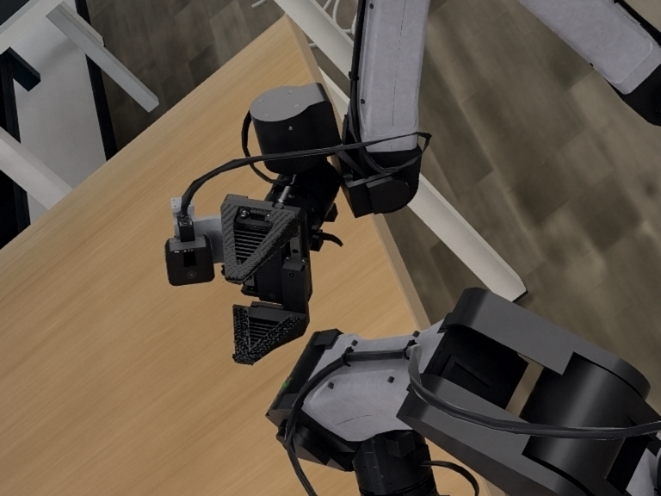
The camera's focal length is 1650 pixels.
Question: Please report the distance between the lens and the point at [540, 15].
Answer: 4.8 feet

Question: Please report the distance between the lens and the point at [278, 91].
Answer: 4.9 feet

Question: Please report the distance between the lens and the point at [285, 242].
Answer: 4.6 feet

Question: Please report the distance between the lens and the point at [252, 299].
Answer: 7.7 feet

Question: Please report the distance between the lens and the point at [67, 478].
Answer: 7.7 feet

